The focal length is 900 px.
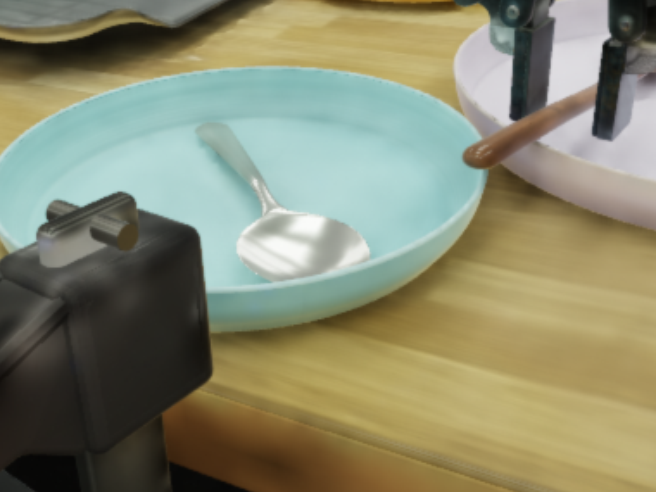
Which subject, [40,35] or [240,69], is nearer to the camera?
[240,69]

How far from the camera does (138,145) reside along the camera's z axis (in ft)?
1.29

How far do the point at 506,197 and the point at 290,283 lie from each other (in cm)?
12.4

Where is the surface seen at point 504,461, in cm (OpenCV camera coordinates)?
(4.4, 5.4, 23.2)

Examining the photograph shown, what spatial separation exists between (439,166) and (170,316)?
0.23m

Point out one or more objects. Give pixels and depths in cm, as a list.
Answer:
- silver spoon (323,239): 31.7 cm
- brown wooden spoon (536,128): 32.8 cm

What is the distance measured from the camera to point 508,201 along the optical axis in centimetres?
34.9

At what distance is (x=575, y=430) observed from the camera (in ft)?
0.79

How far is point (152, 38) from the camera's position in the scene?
20.92 inches

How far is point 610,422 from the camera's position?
0.802 ft

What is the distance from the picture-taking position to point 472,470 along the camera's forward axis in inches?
9.06

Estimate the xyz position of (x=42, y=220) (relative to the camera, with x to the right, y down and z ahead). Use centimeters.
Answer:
(-11.0, -1.0, 33.8)

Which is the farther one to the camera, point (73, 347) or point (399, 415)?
point (399, 415)

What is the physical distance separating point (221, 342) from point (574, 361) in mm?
104

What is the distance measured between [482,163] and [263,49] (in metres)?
0.24

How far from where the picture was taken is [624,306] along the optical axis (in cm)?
28.9

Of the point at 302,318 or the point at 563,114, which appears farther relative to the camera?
the point at 563,114

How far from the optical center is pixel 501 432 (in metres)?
0.24
